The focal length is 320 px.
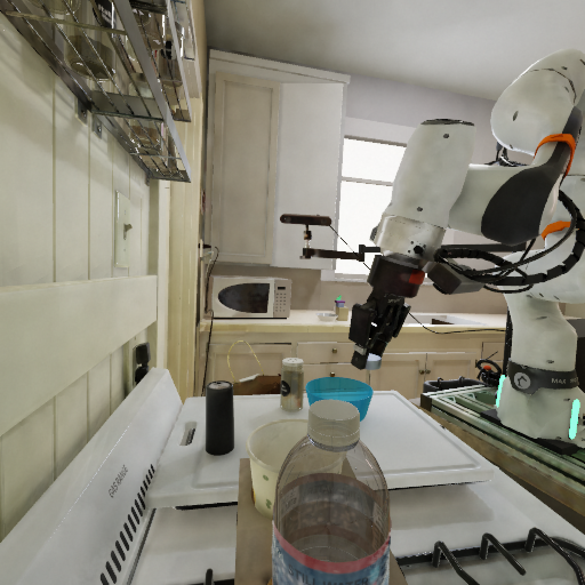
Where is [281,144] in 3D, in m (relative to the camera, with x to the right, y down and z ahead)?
(-0.068, -0.932, 2.041)

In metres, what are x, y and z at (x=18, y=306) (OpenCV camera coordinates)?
(-0.197, 0.010, 0.233)

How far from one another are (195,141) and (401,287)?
1.485 m

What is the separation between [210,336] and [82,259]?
4.571ft

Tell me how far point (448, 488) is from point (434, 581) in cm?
14.3

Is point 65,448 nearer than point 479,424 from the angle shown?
Yes

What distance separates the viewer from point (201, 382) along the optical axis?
1782 mm

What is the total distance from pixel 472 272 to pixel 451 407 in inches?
22.58

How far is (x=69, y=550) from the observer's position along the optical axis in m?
0.247

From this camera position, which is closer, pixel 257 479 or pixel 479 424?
pixel 257 479

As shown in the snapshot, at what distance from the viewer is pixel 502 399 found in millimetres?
754

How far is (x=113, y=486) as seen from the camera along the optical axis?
32.9cm

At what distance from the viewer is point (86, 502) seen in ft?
0.931

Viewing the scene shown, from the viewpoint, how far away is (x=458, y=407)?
826mm

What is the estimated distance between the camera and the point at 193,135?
5.141 feet

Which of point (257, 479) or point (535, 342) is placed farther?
point (535, 342)

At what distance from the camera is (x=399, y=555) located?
1.134 ft
